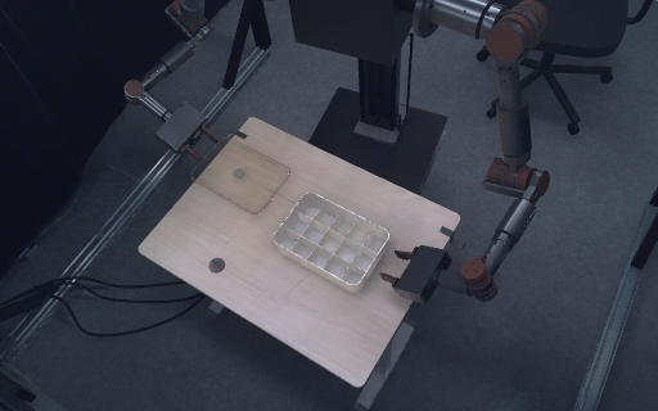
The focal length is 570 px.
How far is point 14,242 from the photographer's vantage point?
7.968 feet

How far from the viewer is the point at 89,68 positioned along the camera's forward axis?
2.554 m

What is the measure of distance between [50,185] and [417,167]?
5.020 ft

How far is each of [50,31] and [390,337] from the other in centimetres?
182.1

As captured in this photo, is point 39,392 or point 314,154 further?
point 39,392

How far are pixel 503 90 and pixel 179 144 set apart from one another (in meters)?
0.976

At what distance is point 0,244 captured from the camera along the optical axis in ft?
7.743

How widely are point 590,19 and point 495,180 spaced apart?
1254mm

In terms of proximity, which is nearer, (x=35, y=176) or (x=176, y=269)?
(x=176, y=269)

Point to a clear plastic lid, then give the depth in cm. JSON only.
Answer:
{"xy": [256, 174], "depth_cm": 186.3}

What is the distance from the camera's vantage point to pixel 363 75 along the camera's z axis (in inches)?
78.69

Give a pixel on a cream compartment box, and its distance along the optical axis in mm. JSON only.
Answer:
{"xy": [311, 242], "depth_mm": 1678}

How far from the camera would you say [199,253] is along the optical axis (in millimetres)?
1742

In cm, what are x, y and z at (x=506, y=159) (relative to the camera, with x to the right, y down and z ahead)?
(43.9, -11.2, 141.7)

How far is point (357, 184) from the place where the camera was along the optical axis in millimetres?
1826

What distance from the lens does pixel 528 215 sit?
4.487 feet

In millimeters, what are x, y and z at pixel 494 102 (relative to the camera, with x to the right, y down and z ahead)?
(757, -475, 2636)

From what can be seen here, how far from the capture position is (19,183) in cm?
229.9
